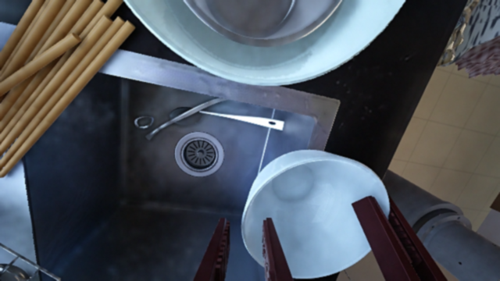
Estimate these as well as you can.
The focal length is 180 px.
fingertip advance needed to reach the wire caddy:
0.065 m
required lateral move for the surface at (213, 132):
Left
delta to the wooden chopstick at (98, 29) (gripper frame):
0.134 m to the left, 0.161 m up, 0.051 m forward
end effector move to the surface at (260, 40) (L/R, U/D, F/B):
0.010 m to the right, 0.133 m up, 0.010 m forward
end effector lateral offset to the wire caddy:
0.221 m to the left
